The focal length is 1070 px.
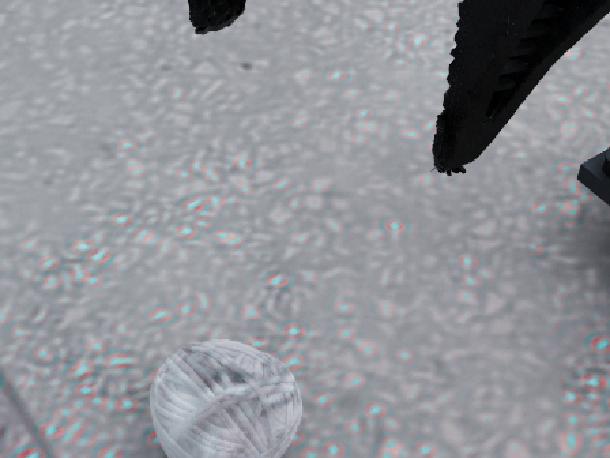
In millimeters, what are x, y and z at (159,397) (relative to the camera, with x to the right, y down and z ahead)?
(-71, 82, 517)

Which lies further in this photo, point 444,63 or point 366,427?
point 444,63

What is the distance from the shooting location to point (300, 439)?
56.6 centimetres

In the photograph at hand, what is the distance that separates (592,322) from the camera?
0.62 meters

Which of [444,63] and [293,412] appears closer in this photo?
[293,412]

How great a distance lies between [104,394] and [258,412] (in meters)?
0.12

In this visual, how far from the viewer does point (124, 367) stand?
59.7 cm

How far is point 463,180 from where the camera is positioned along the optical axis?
2.270 feet

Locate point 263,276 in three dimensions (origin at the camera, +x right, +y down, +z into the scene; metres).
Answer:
(-0.025, 0.028, 0.641)

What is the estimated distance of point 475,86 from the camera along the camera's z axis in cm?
26.7

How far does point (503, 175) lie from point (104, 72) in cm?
28.5

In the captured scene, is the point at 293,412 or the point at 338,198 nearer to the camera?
the point at 293,412

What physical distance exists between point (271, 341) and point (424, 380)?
0.290 ft

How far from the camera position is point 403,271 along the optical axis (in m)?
0.64

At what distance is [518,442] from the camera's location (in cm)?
56.6

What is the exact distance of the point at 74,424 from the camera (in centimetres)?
57.2

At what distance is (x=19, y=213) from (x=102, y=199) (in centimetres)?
5.3
